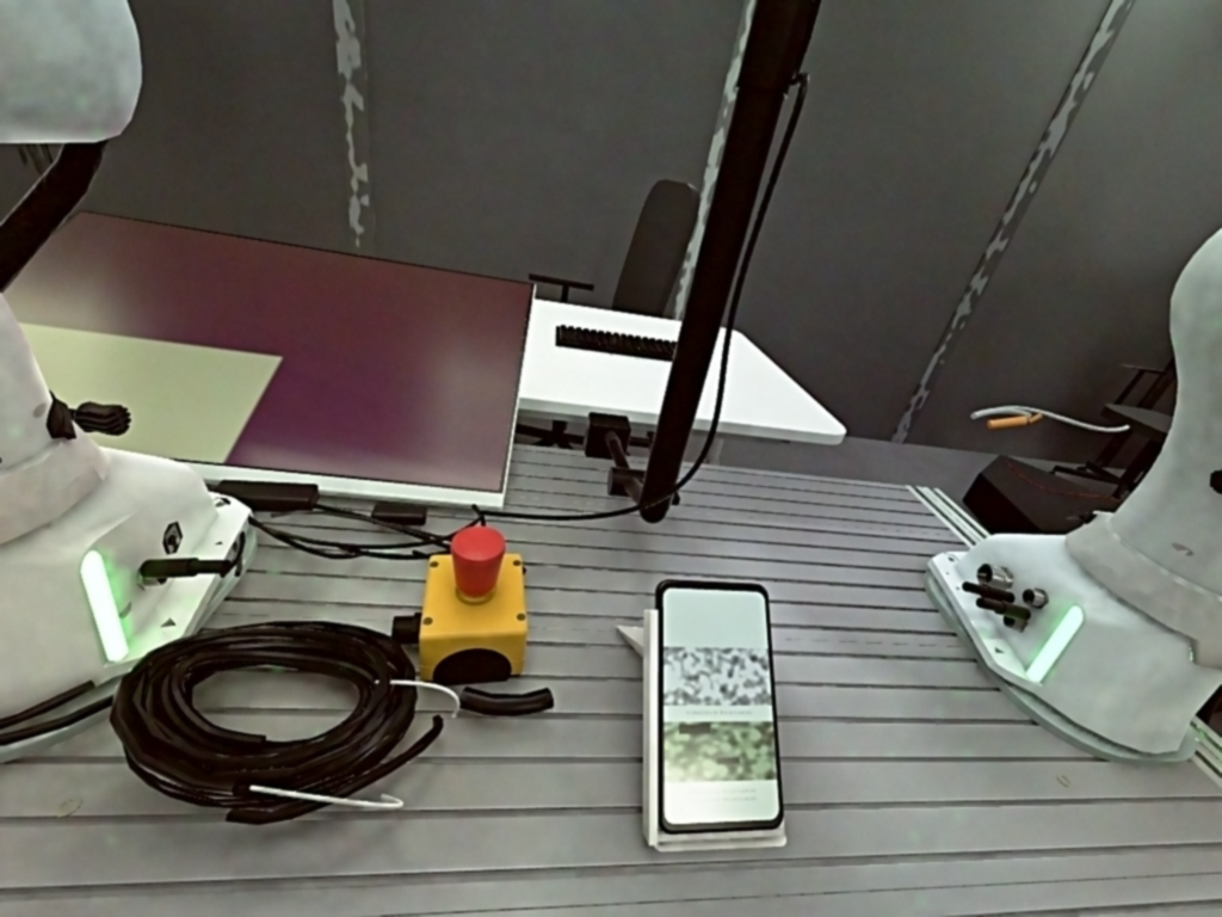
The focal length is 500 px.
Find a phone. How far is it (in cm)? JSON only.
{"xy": [730, 674], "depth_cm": 32.4}
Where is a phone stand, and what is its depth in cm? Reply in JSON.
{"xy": [641, 639], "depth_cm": 38.4}
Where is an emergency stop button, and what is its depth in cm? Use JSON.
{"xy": [477, 586], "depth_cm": 34.2}
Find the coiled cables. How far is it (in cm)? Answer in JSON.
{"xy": [183, 726], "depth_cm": 27.3}
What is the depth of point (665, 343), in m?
1.26
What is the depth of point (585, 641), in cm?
40.8
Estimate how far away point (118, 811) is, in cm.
26.3
